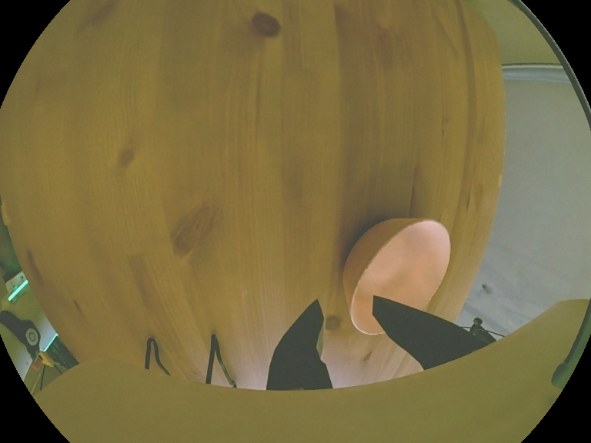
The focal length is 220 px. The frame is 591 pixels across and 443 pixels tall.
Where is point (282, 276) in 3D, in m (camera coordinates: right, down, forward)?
(-0.012, 0.050, 0.195)

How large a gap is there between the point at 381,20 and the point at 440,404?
0.871 feet

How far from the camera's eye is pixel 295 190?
0.172 metres

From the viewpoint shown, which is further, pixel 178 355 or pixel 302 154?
pixel 178 355

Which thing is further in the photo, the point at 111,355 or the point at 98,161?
the point at 111,355

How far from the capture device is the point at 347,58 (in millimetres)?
145

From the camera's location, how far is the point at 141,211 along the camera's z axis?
0.140 m

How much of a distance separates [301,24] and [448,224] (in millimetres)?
289

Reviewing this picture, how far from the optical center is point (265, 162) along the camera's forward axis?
6.21 inches

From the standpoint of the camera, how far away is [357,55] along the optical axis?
0.146 metres

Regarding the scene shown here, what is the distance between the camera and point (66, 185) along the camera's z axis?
0.356 feet

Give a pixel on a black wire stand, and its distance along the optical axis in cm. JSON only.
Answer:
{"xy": [213, 348], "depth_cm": 17.3}

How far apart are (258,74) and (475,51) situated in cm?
33.7

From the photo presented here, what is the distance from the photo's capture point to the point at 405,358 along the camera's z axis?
1.178ft

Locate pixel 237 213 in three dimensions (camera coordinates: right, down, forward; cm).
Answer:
(-4.5, -0.6, 16.4)

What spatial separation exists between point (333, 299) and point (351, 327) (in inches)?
2.61

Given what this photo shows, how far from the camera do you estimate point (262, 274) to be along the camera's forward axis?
18.8cm

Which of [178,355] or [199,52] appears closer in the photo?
[199,52]
